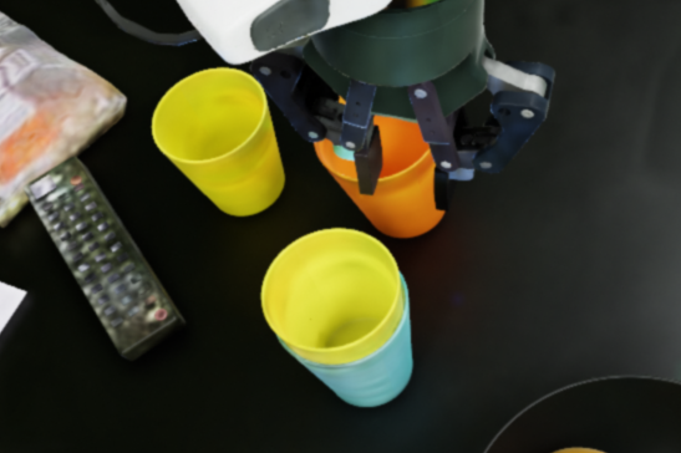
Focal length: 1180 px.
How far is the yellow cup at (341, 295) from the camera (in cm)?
65.7
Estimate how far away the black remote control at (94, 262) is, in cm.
78.7
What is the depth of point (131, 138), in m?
0.884
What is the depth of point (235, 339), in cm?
76.4
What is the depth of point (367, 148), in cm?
58.0
